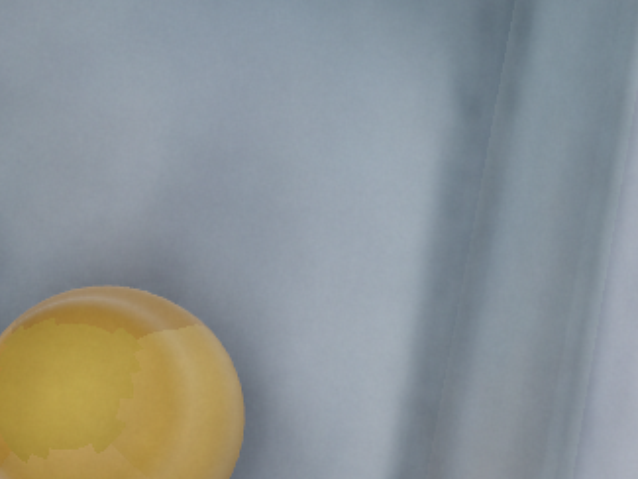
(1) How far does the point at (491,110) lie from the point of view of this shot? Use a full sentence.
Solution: The camera sees the point at (491,110) at a depth of 22.9cm.
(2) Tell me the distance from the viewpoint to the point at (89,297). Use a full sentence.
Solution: The picture puts the point at (89,297) at a depth of 19.8cm.
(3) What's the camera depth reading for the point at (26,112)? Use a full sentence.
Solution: The estimated depth of the point at (26,112) from the camera is 23.0cm.
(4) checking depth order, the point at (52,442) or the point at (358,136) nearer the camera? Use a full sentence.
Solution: In this photo, of the point at (52,442) and the point at (358,136), the one closer to the camera is the point at (52,442).
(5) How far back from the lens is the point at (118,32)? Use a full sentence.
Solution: The estimated depth of the point at (118,32) from the camera is 23.2cm.
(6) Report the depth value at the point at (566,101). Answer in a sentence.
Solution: The camera's distance to the point at (566,101) comes out to 19.8cm.
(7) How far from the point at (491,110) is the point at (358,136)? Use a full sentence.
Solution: The real-world distance between the point at (358,136) and the point at (491,110) is approximately 1.9cm.
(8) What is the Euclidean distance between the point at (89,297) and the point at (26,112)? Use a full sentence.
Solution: The real-world distance between the point at (89,297) and the point at (26,112) is approximately 4.2cm.
